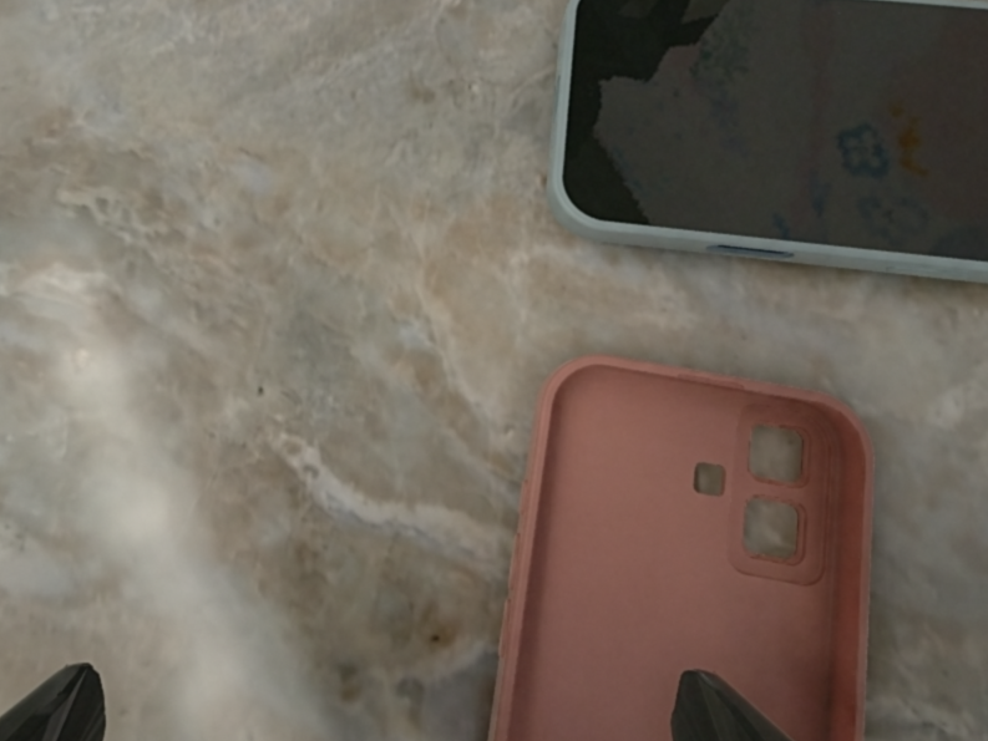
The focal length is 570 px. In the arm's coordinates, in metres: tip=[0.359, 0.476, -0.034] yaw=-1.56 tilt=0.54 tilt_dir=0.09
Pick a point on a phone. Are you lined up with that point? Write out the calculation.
Phone: pixel (765, 79)
Where the gripper would land: (401, 608)
Error right in the picture ≈ 0.090 m
Error up in the picture ≈ 0.132 m
Picture right, in the arm's axes = (cos(yaw), sin(yaw)) = (cos(-1.56), sin(-1.56)) = (0.011, -1.000)
Picture up, in the arm's axes = (-sin(yaw), cos(yaw)) = (1.000, 0.011)
Move = error right × picture right + error up × picture up = 0.090 × (0.011, -1.000) + 0.132 × (1.000, 0.011) = (0.133, -0.089) m
New position = tip + move = (0.359, 0.476) + (0.133, -0.089) = (0.492, 0.387) m
Length of the move = √(0.133² + (-0.089)²) = 0.160 m
Lined up (within 0.02 m)? 0.160 ≥ 0.02, so no
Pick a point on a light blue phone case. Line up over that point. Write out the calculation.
Light blue phone case: pixel (961, 270)
Where the gripper would land: (401, 608)
Error right in the picture ≈ 0.132 m
Error up in the picture ≈ 0.082 m
Picture right, in the arm's axes = (cos(yaw), sin(yaw)) = (cos(-1.56), sin(-1.56)) = (0.011, -1.000)
Picture up, in the arm's axes = (-sin(yaw), cos(yaw)) = (1.000, 0.011)
Move = error right × picture right + error up × picture up = 0.132 × (0.011, -1.000) + 0.082 × (1.000, 0.011) = (0.083, -0.131) m
New position = tip + move = (0.359, 0.476) + (0.083, -0.131) = (0.442, 0.345) m
Length of the move = √(0.083² + (-0.131)²) = 0.155 m
Lined up before moving (within 0.02 m)? 0.155 ≥ 0.02, so no
